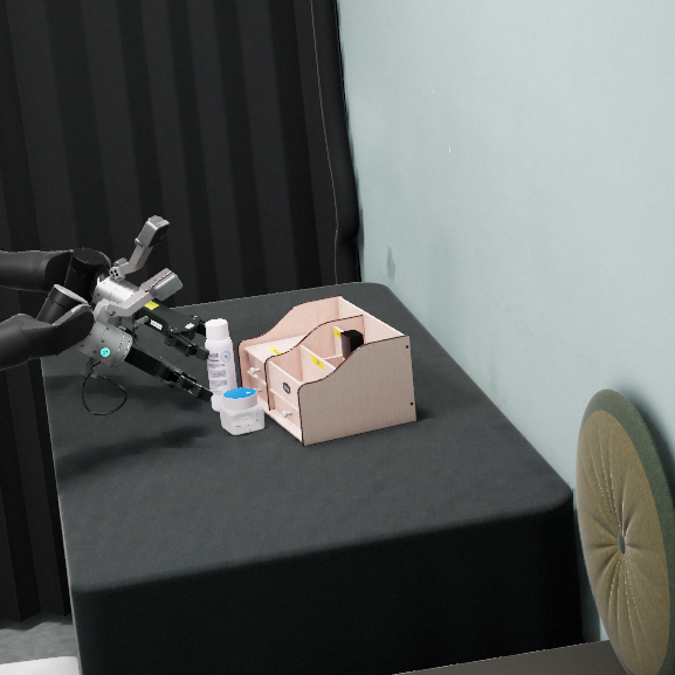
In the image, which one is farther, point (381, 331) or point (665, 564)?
point (381, 331)

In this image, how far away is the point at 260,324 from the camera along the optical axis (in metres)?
3.650

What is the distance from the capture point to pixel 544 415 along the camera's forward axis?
2.895 m

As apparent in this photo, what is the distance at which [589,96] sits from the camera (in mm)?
2478

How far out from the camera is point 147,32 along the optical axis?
391.7 centimetres

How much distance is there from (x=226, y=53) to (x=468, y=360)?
3.228ft

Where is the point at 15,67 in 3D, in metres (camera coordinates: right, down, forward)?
(-0.636, -0.534, 3.902)

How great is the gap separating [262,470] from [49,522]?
132.3 centimetres

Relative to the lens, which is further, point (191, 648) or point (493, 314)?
point (493, 314)

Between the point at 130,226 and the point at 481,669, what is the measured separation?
5.433 ft

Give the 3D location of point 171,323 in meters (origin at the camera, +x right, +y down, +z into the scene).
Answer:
(-0.268, -0.023, 3.183)

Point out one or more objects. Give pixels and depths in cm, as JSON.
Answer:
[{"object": "wooden tiered storage box", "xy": [381, 398], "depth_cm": 303.8}, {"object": "square jar", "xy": [241, 420], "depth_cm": 308.0}]

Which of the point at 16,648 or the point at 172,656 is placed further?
the point at 16,648

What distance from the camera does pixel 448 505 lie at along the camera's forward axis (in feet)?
8.960

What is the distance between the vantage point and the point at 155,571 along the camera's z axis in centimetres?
260.6

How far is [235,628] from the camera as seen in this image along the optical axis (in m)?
2.635

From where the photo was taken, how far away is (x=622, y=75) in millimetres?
2341

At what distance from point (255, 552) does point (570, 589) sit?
45.6cm
